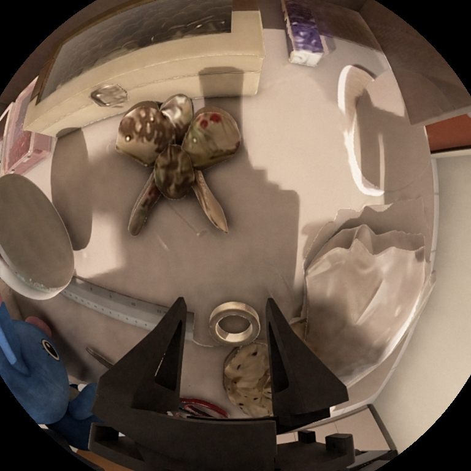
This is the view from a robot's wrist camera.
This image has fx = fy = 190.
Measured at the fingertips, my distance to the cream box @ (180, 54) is 15.4 cm.
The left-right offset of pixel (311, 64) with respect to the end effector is 7.0 cm right.
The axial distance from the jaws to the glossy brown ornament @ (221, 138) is 5.8 cm.
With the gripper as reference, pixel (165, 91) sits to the left.
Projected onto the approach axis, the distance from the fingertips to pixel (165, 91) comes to 6.7 cm.
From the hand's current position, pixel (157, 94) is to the left.
